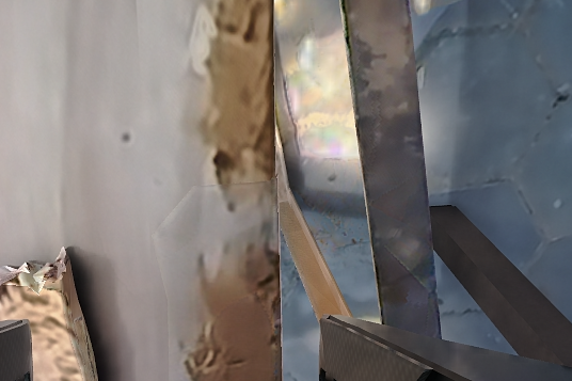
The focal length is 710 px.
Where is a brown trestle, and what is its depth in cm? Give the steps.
Pixel: (396, 191)
Endpoints: (351, 91), (417, 84)
Size in pixels = √((417 − 351)² + (91 − 84)²) = 66 px
Real size ≈ 3.1 cm
Distance from the camera = focal length × real size / size in pixels = 710 × 3.1 / 66 = 33.3 cm
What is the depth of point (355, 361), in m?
0.101
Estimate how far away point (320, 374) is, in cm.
12.6
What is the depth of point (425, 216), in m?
0.347
